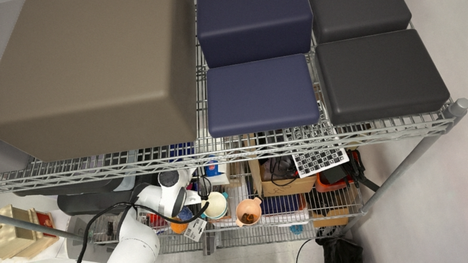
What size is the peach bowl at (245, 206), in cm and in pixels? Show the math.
True size ~ 12.4 cm
Opposite edges: (248, 199), (248, 225)
Size in the image = 225 - 199 = 26 px
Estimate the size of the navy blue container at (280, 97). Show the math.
True size ~ 23.5 cm
Opposite edges: (207, 103), (313, 88)
Size in the image = sqrt((313 - 207)**2 + (103 - 88)**2) = 107 px
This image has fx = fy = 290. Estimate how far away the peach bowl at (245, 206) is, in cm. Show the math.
Distance from the camera = focal length * true size / size in the image = 290 * 12.4 / 26 = 138.3 cm
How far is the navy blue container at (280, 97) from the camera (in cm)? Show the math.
Distance from the camera = focal length * true size / size in the image = 290 * 23.5 / 107 = 63.7 cm
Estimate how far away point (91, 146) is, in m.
0.639
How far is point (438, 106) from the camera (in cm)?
57.4
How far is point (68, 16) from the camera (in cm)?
64.4
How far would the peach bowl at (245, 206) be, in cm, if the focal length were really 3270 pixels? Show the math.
Distance from the camera = focal length * true size / size in the image = 3270 * 12.4 / 26 = 1559.5 cm
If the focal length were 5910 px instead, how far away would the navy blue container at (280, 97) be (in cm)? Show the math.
Distance from the camera = focal length * true size / size in the image = 5910 * 23.5 / 107 = 1298.0 cm
